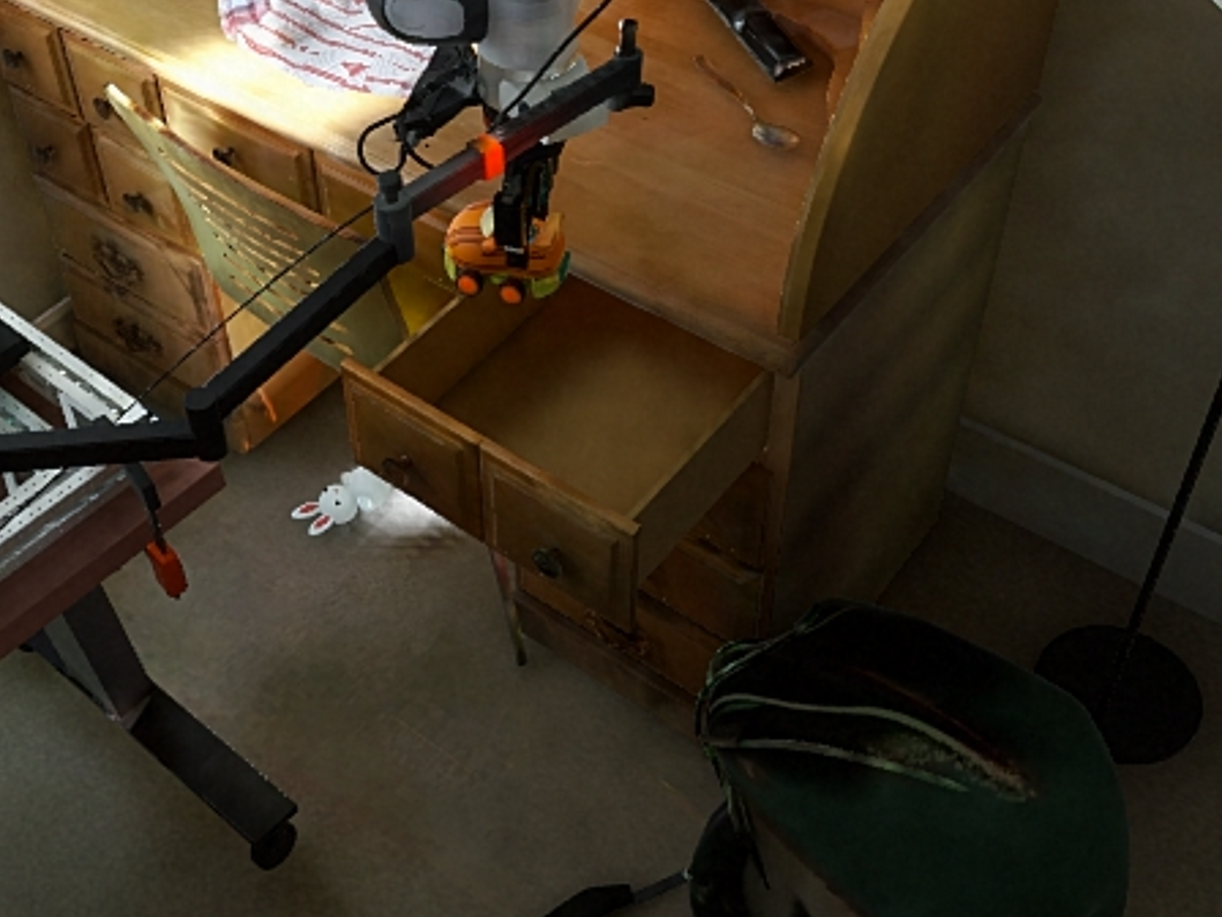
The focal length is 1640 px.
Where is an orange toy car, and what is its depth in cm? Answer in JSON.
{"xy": [473, 271], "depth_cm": 154.0}
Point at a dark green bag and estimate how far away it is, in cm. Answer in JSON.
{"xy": [931, 839], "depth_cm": 159.3}
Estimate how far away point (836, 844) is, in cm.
164.2
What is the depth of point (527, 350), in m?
1.785
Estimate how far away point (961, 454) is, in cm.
226.7
